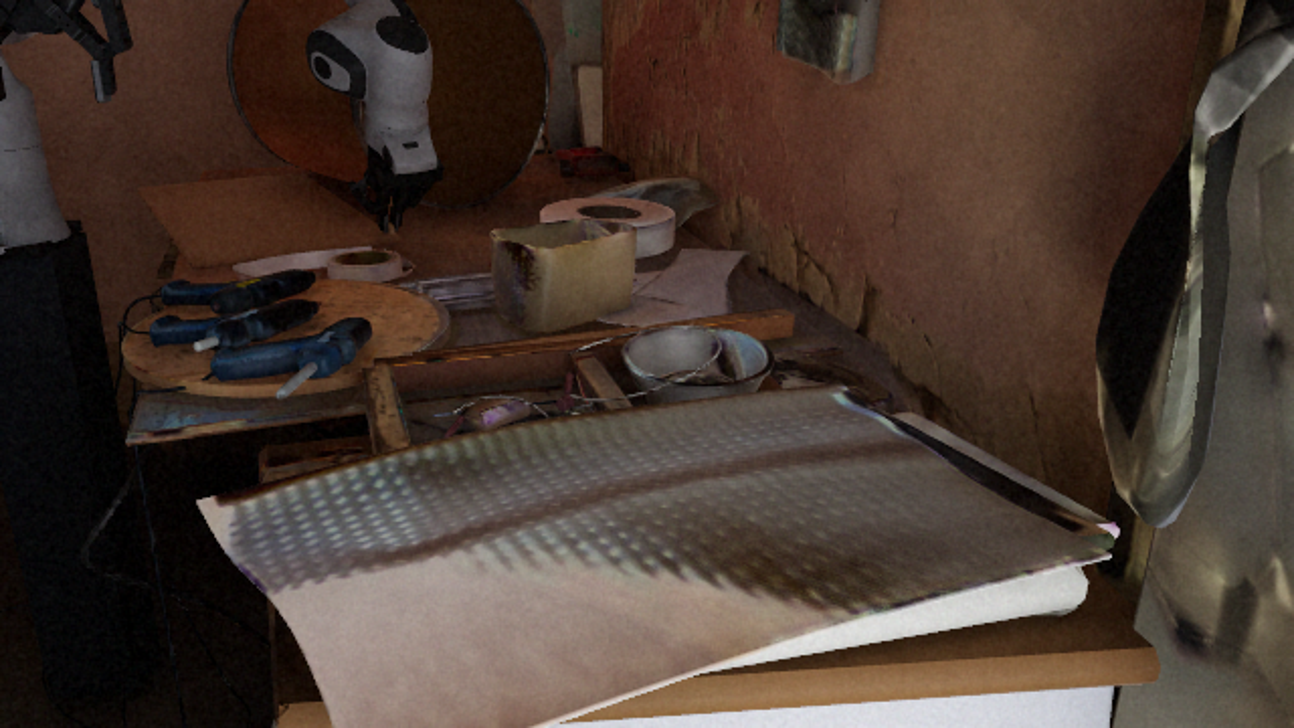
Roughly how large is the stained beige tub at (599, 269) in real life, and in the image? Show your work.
True size ≈ 17.8 cm
Opposite edges: (493, 284), (634, 266)
Size in pixels = √((634 − 493)² + (284 − 266)²) = 142 px
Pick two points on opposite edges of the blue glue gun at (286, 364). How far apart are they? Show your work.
True size ≈ 15.0 cm
Opposite edges: (220, 381), (363, 346)
Size in pixels = √((363 − 220)² + (381 − 346)²) = 147 px
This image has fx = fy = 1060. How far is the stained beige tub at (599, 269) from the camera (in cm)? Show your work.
Distance = focal length × true size / size in pixels = 1060 × 17.8 / 142 = 132.9 cm
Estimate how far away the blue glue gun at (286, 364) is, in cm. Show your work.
Distance = focal length × true size / size in pixels = 1060 × 15.0 / 147 = 108.2 cm
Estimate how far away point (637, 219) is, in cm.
163.3
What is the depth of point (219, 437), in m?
2.650
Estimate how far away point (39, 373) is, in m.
1.621
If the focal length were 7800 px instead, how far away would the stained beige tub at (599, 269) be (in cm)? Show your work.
Distance = focal length × true size / size in pixels = 7800 × 17.8 / 142 = 977.7 cm
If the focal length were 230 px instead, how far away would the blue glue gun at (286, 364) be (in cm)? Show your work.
Distance = focal length × true size / size in pixels = 230 × 15.0 / 147 = 23.5 cm
